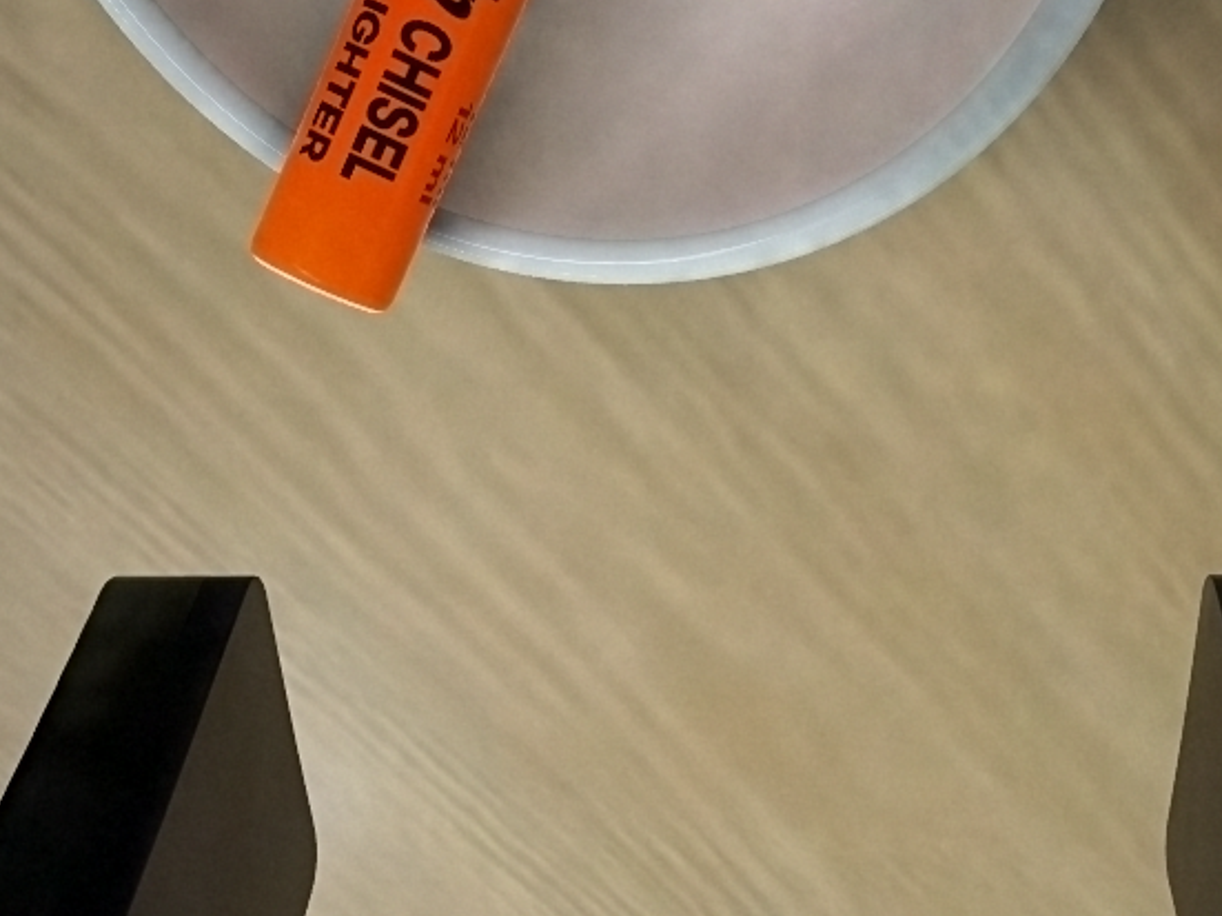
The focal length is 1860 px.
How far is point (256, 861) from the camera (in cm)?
9.4
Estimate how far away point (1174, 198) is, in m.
0.28
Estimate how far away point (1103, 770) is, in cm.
35.7
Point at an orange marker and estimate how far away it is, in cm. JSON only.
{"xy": [384, 156], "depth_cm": 21.3}
